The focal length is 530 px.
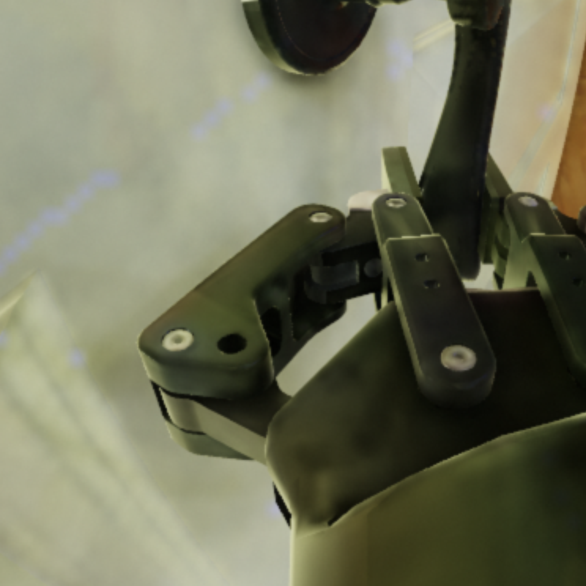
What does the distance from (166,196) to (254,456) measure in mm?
64

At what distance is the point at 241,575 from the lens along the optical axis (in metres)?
0.252

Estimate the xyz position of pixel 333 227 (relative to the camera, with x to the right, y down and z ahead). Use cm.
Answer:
(0.9, -1.4, 11.6)

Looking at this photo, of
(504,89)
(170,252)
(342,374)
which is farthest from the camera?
(504,89)

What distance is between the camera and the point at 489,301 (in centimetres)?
9.5

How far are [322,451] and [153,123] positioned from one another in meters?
0.077

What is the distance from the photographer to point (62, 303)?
106 mm

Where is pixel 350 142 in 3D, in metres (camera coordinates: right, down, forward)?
(0.020, -0.054, 0.186)

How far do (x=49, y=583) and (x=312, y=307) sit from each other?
0.112 meters

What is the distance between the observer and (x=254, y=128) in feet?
0.453

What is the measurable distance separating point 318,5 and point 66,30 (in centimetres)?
7.2

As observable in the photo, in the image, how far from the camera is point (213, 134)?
0.413 ft

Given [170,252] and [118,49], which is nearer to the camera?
[118,49]

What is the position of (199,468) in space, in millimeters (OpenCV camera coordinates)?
(-34, 62, 179)

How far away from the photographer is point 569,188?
3.323 ft

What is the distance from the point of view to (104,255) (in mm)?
112

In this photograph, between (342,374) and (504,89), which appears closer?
(342,374)

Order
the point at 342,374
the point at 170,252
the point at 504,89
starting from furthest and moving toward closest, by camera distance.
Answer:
the point at 504,89
the point at 170,252
the point at 342,374

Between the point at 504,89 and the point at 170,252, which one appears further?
the point at 504,89

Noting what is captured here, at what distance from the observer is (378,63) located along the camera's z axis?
0.593 ft

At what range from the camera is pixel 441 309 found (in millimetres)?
84

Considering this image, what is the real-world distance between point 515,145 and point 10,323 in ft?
1.578

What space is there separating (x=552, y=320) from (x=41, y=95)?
10.0 centimetres
